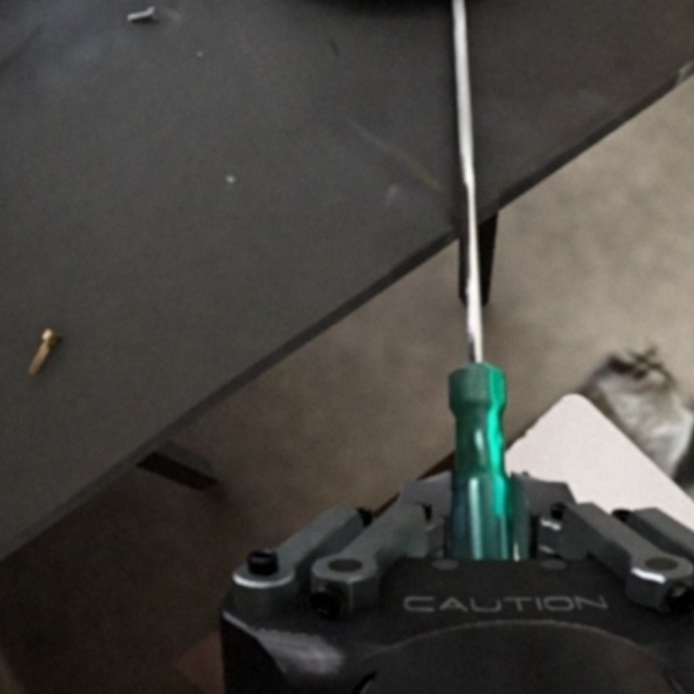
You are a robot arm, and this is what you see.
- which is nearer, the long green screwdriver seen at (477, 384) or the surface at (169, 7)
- The long green screwdriver seen at (477, 384)
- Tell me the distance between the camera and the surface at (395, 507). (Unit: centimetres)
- 15.1 cm
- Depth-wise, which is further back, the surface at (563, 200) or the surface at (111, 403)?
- The surface at (563, 200)
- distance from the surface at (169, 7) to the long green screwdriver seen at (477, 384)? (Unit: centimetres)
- 22.5 cm
